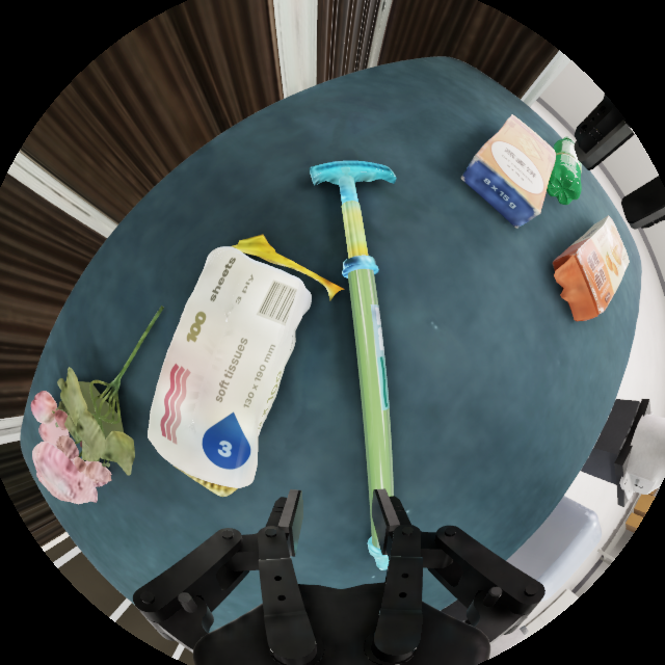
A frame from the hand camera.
whether the orange biscuit box @ 603,251 is farther from the viewer than the pink artificial flowers @ 86,416
(Y/N) Y
Depth estimate for the point at 182,445, please. 5.9 inches
Checking: how far is the pink artificial flowers @ 86,416 from the orange biscuit box @ 603,251? 25.8 inches
